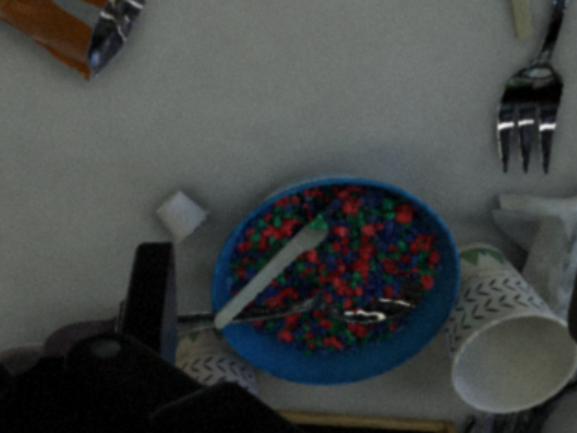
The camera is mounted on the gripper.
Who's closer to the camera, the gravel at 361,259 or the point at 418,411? the gravel at 361,259
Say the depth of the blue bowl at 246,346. 0.603 metres
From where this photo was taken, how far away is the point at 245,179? 0.601 metres
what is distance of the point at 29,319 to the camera 0.645 metres
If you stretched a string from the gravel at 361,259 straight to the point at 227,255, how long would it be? 0.098 metres
